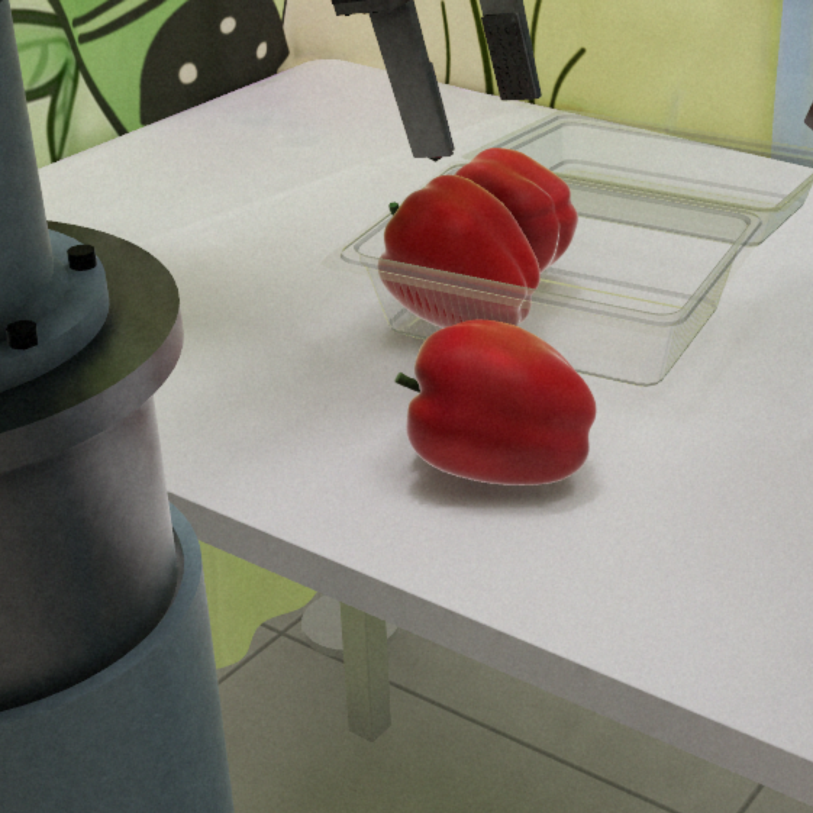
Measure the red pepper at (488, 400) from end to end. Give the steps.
True size ≈ 10.5 cm
Edge pixels: (395, 383), (594, 421)
Size in pixels = √((594 - 395)² + (421 - 383)²) = 203 px
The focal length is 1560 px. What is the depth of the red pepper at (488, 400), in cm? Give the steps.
Depth = focal length · true size / size in pixels = 1560 · 10.5 / 203 = 80.7 cm
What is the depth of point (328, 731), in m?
1.742
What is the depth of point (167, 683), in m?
0.595
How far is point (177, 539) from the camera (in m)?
0.647
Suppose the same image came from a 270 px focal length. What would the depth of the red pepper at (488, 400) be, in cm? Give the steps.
Depth = focal length · true size / size in pixels = 270 · 10.5 / 203 = 14.0 cm
